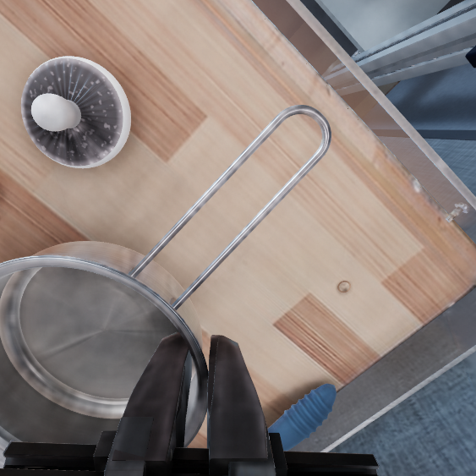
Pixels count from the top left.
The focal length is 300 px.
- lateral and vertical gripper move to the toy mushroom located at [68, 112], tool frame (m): left 0.047, then up 0.093
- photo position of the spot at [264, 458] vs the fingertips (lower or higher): lower
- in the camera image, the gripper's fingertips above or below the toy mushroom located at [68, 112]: below
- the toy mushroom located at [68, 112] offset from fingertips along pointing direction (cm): 1.7
